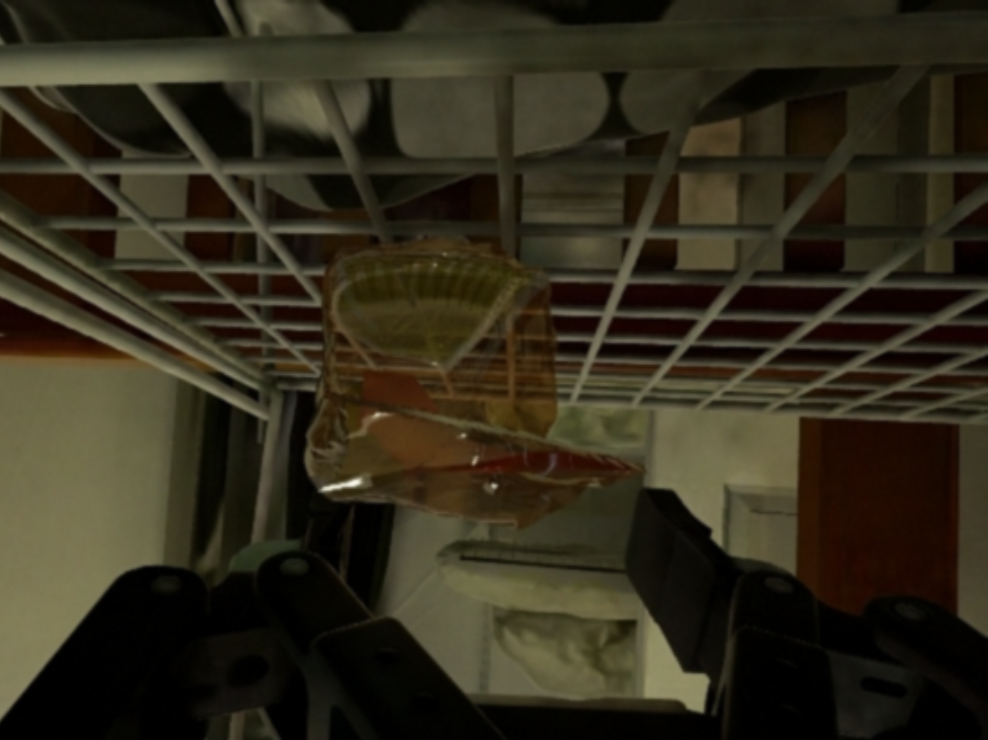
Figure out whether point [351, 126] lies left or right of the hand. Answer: Left.
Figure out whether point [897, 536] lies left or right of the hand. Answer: Right.
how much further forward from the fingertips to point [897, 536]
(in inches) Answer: Roughly 8.6 in.
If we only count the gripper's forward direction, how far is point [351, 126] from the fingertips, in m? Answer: Roughly 0.251 m.
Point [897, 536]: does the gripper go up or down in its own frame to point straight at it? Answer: Down.
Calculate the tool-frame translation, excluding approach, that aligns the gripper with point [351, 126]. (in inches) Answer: Left 1.4 in / up 3.3 in.
